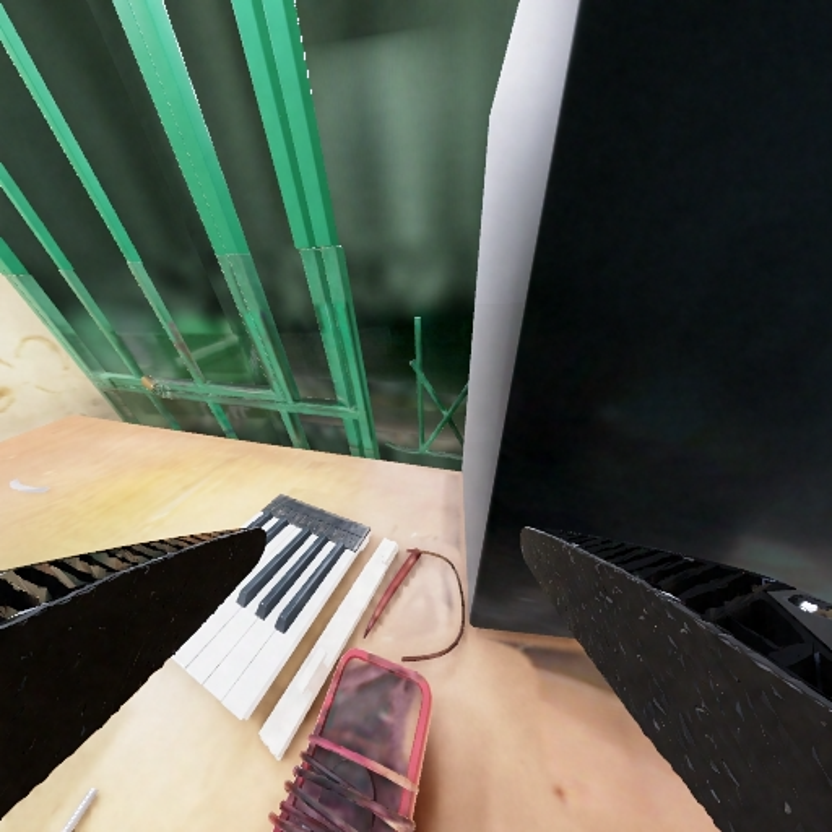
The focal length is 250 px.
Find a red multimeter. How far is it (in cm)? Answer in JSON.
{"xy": [382, 710], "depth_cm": 17.6}
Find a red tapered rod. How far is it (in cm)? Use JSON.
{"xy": [400, 574], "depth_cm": 28.3}
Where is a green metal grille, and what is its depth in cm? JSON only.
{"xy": [156, 62], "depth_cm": 30.3}
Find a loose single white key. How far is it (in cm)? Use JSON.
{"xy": [355, 602], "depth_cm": 26.3}
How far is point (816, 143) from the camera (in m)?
0.064
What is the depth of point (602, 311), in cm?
8.9
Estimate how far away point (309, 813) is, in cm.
14.4
